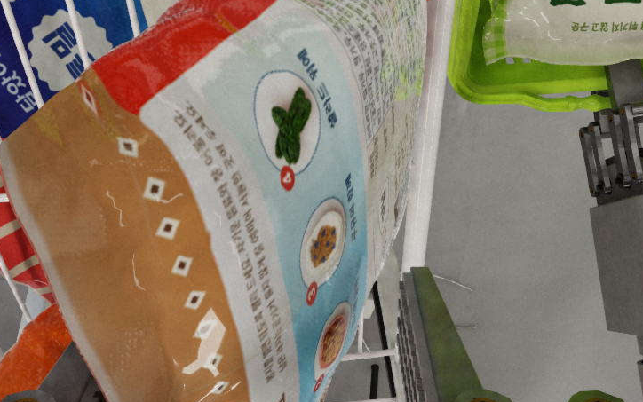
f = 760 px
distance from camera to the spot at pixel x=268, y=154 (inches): 6
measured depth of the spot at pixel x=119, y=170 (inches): 5
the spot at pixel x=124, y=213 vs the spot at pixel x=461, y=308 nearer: spot at pixel x=124, y=213
